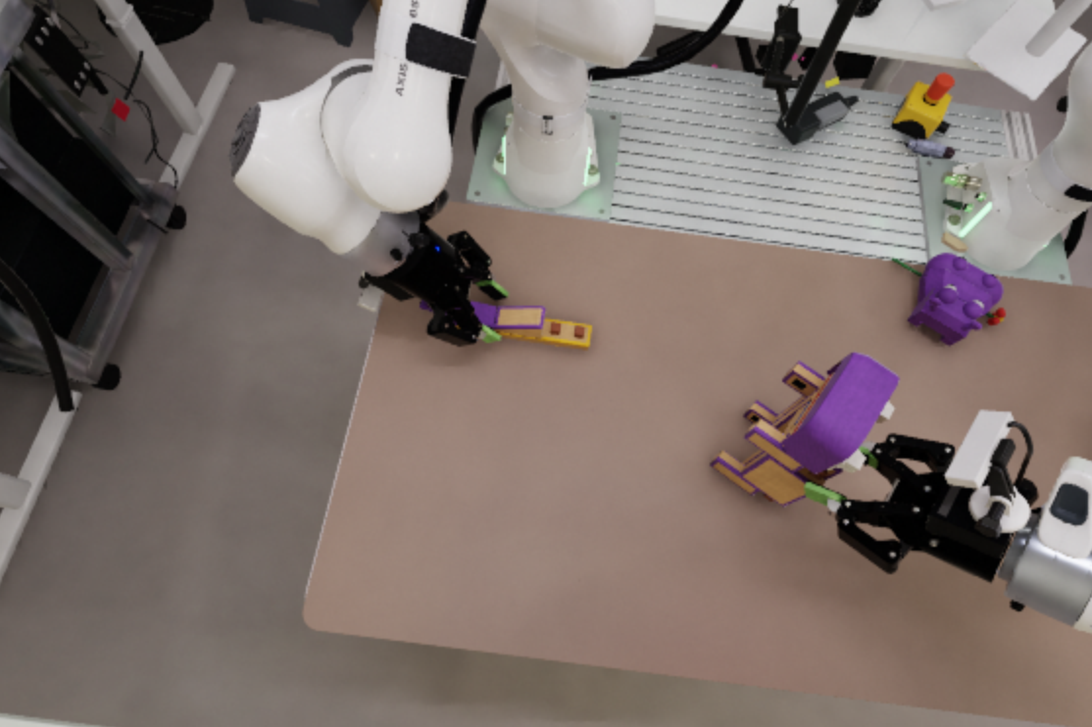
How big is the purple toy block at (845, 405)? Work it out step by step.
Real span ≈ 12.0 cm
Edges: (805, 466), (876, 360)
Span in the image = sqrt((876 - 805)^2 + (466 - 360)^2) = 128 px
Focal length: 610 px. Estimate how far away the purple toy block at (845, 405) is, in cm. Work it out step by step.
Depth = focal length * real span / span in the image = 610 * 12.0 / 128 = 57.2 cm
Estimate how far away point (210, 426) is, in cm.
162.4
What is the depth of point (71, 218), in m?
1.395
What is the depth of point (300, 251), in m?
1.831
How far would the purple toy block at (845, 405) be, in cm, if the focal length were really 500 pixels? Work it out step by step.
Depth = focal length * real span / span in the image = 500 * 12.0 / 128 = 46.9 cm
